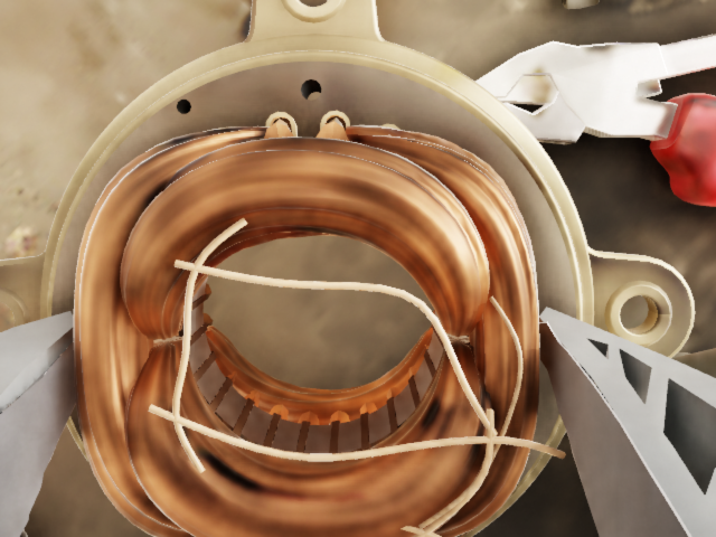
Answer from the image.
camera to pixel column 391, row 317 longer than camera to the copper wound stator at column 200, row 472?
=> yep
In three-dimensional space, how far apart are the copper wound stator at column 200, row 472 and pixel column 468, row 422?
=> approx. 39 millimetres
From the camera's point of view, is pixel column 274, row 519 or pixel column 232, row 310 farther away?
=> pixel column 232, row 310
What's the depth to pixel column 468, row 422?
=> approx. 120 millimetres
From the camera, how far is pixel column 355, row 445?
=> approx. 149 millimetres
Is the camera more than 200 millimetres away from pixel column 500, row 357?
=> nope
What's the distance from my viewpoint to pixel column 329, row 77?
=> approx. 140 millimetres
